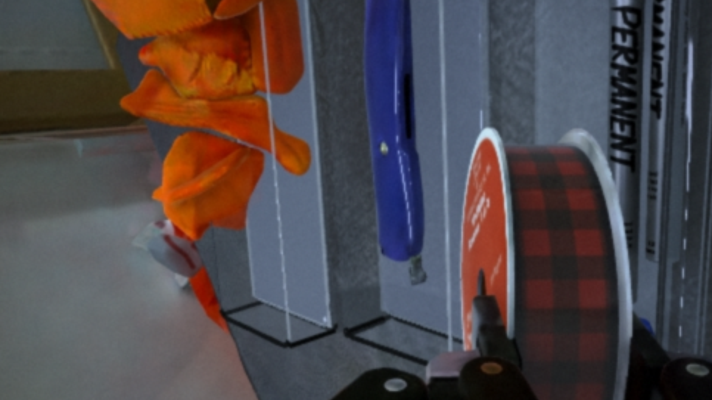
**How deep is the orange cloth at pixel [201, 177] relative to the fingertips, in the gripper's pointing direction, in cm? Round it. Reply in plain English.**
16 cm more.

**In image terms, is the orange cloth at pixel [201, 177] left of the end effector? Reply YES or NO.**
YES

